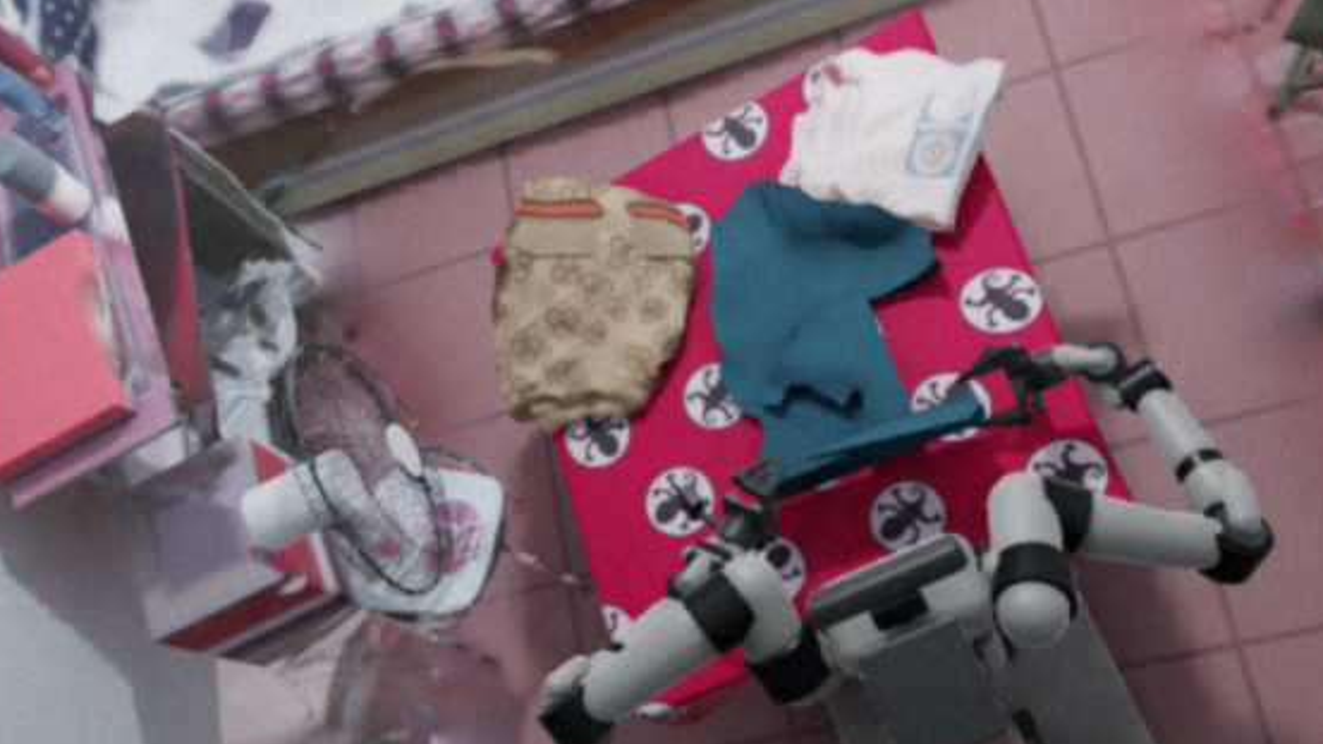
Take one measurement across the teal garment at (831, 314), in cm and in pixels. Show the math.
True span ≈ 34.5 cm
Endpoints: (722, 357), (925, 279)
Span in the image = √((925 − 722)² + (357 − 279)²) = 217 px
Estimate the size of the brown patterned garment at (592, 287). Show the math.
True span ≈ 43.0 cm
Endpoints: (560, 430), (616, 187)
Span in the image = √((616 − 560)² + (430 − 187)²) = 249 px
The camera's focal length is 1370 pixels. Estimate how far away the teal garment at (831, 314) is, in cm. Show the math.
Distance = focal length × true span ÷ span in the image = 1370 × 34.5 ÷ 217 = 217.8 cm
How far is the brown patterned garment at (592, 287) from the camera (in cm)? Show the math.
Distance = focal length × true span ÷ span in the image = 1370 × 43.0 ÷ 249 = 236.6 cm
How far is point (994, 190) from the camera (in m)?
2.195
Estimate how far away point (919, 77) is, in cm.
218.2
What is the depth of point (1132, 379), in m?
1.881
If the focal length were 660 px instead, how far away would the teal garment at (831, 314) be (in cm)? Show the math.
Distance = focal length × true span ÷ span in the image = 660 × 34.5 ÷ 217 = 104.9 cm
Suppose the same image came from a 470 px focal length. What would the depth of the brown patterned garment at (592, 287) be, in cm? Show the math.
Distance = focal length × true span ÷ span in the image = 470 × 43.0 ÷ 249 = 81.2 cm
